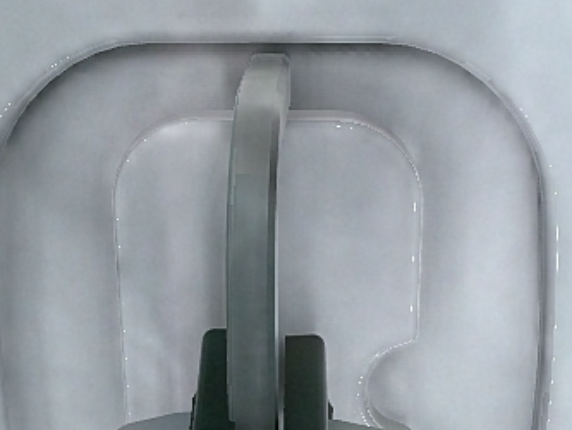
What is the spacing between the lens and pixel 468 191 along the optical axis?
214mm

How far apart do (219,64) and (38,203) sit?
0.039 m

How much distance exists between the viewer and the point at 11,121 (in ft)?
0.678

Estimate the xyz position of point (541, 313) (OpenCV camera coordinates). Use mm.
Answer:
(44, 17, 220)

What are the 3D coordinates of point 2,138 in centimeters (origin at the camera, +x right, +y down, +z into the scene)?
(-4.6, -1.2, 20.8)

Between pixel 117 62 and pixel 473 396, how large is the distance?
0.281 ft

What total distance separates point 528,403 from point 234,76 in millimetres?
79

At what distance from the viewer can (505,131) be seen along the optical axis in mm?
210

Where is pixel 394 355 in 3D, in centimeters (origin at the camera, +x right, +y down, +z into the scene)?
(1.9, 2.5, 22.5)

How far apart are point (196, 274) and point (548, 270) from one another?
59mm

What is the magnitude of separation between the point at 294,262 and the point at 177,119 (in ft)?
0.100

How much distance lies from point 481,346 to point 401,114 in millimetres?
45

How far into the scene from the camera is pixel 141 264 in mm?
213

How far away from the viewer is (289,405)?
0.187 m

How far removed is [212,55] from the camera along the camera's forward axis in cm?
20.7

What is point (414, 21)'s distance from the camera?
0.650ft

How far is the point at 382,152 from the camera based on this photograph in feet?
0.676

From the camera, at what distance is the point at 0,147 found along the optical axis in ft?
0.685
